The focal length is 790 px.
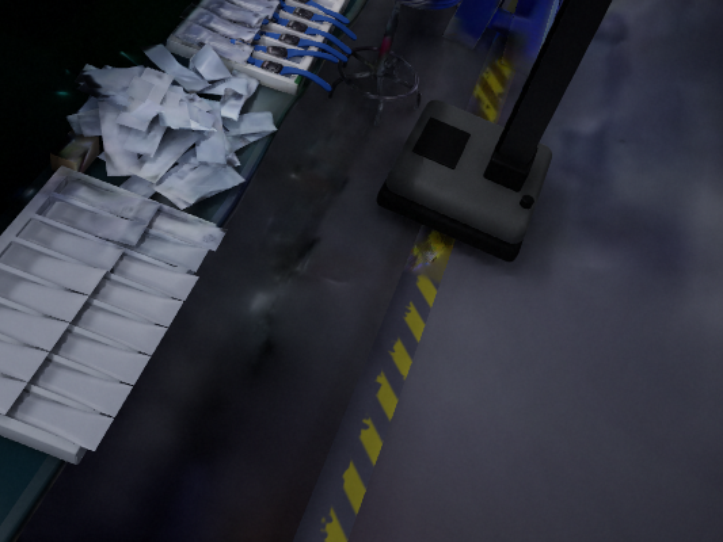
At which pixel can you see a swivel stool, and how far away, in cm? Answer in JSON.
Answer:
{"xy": [379, 72], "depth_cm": 291.0}

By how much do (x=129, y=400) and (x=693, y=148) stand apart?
2.448 meters

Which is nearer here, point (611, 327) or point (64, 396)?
point (64, 396)

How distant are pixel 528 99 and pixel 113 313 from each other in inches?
58.77

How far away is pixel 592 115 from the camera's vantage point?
3.232 m

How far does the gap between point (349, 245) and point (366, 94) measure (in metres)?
0.647

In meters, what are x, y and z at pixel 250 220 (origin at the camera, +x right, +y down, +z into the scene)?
(-0.348, -0.159, 2.485)

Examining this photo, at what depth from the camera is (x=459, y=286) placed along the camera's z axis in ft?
8.201

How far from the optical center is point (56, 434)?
112.4 centimetres

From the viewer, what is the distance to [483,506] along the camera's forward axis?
6.717ft

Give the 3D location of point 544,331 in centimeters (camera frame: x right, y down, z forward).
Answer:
(56.8, 18.7, 246.0)

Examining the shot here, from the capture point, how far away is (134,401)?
202.1 cm

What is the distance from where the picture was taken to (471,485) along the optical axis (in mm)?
2076

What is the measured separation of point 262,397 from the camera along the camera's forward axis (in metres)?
2.106

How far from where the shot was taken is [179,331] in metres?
2.179

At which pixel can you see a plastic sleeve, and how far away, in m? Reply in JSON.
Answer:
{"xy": [204, 19], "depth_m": 1.766}

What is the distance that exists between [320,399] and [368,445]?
179 millimetres

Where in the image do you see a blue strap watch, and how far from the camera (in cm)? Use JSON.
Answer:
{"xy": [295, 11], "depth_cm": 190.1}

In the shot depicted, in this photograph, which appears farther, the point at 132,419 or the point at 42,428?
the point at 132,419

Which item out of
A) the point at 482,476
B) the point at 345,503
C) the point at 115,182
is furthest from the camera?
the point at 482,476
